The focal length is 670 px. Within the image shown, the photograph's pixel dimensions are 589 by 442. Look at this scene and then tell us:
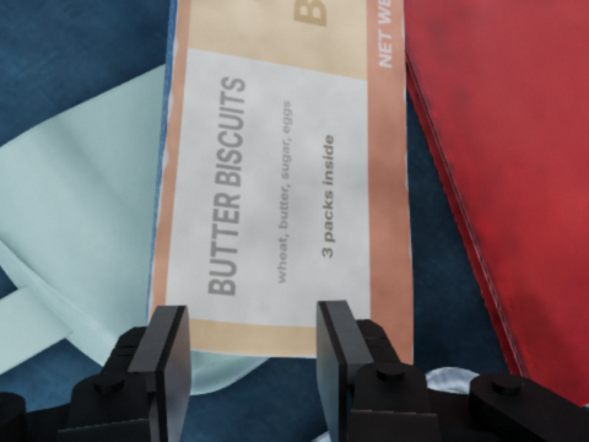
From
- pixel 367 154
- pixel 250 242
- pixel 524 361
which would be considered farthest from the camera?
pixel 524 361

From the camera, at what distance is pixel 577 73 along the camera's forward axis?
0.33 metres

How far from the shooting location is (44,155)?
0.24m

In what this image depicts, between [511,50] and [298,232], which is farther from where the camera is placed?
[511,50]

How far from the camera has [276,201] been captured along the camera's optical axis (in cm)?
22.7

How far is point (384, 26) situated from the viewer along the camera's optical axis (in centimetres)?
25.8

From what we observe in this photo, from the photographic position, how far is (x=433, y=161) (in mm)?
315

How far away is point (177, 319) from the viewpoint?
0.14 metres

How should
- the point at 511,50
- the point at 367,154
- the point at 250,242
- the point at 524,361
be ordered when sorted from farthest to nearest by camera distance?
1. the point at 511,50
2. the point at 524,361
3. the point at 367,154
4. the point at 250,242

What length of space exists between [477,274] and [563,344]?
50 mm

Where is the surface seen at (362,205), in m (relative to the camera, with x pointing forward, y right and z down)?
(0.238, 0.024, -0.005)

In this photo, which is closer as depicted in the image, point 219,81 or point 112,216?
point 219,81

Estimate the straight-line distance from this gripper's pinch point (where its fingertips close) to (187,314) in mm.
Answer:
18

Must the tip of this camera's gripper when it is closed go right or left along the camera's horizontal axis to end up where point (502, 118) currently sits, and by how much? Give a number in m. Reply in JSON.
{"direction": "right", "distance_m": 0.108}

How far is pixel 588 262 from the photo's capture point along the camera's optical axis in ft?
1.04

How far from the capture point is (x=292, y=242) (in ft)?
0.74

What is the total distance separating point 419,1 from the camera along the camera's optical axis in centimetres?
31.2

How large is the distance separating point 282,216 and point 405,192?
5.0 centimetres

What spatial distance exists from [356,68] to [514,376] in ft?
0.53

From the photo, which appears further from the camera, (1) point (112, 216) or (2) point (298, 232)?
(1) point (112, 216)

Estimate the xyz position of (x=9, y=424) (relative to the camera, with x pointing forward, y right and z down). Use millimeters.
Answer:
(102, -43, 31)

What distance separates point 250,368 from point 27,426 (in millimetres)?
177

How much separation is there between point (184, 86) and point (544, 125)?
0.18 m

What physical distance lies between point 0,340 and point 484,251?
0.675 ft

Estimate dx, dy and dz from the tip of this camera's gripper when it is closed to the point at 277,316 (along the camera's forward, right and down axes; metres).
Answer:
(0.066, 0.004, 0.001)

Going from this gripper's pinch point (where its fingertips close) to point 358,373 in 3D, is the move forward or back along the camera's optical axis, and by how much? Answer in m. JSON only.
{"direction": "back", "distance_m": 0.037}

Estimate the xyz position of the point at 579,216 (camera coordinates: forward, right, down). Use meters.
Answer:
(0.320, 0.137, -0.002)
